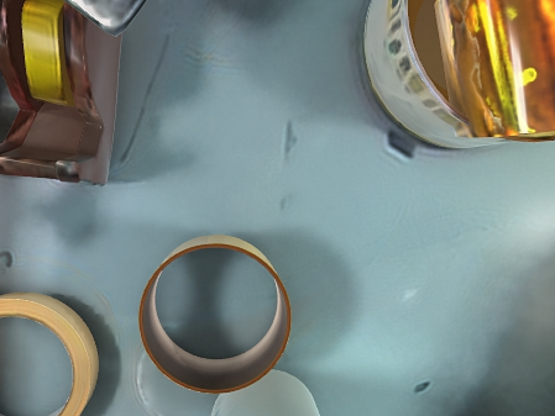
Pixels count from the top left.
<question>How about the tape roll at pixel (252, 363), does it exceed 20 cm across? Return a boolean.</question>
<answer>false</answer>
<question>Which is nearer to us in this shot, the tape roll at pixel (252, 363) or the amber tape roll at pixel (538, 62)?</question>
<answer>The amber tape roll, it seems.</answer>
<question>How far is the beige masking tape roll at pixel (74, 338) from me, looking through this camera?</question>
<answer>The camera is 37 cm from the beige masking tape roll at pixel (74, 338).</answer>
